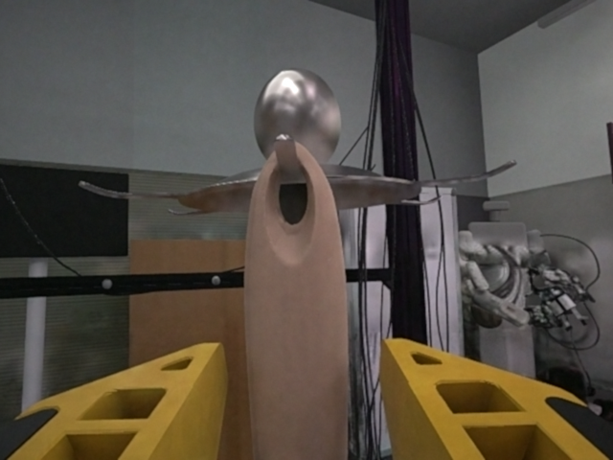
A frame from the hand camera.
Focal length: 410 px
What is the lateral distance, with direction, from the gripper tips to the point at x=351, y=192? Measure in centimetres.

2.1 cm right

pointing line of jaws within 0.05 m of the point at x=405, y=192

yes

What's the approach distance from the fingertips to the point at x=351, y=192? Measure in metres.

0.083 m

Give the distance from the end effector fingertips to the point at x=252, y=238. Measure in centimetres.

3.0 cm

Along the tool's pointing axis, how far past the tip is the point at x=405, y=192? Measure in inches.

2.2 in

